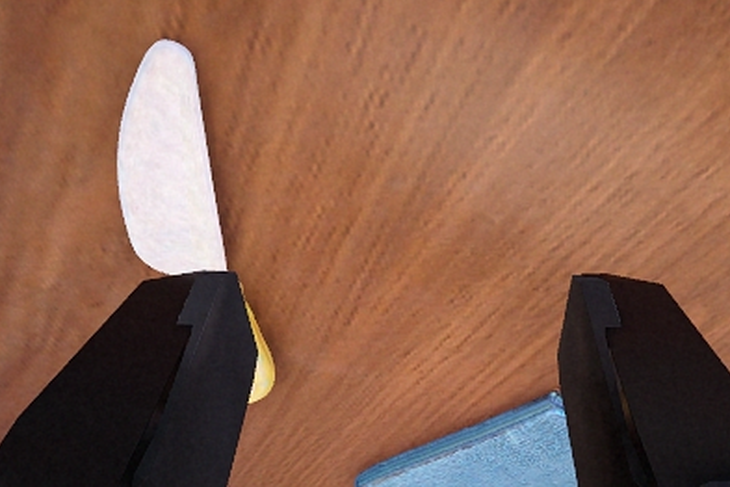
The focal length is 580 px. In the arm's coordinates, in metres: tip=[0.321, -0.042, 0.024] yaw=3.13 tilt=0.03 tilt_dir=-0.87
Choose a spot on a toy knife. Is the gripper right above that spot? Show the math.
Toy knife: at (166, 194)
Spot straight below the gripper: (413, 111)
Offset right in the image: about -0.066 m
Offset up in the image: about -0.023 m
Image right, in the arm's axes = (cos(yaw), sin(yaw)) = (cos(3.13), sin(3.13)) = (-1.000, 0.012)
Image up, in the arm's axes = (-sin(yaw), cos(yaw)) = (-0.012, -1.000)
Move = offset right * image right + offset up * image up = -0.066 * (-1.000, 0.012) + (-0.023) * (-0.012, -1.000) = (0.066, 0.022) m
Goal = tip + move = (0.321, -0.042) + (0.066, 0.022) = (0.387, -0.020) m
Length of the move = sqrt(0.066^2 + 0.022^2) = 0.070 m
Lined up (within 0.02 m)? 0.070 >= 0.02, so no
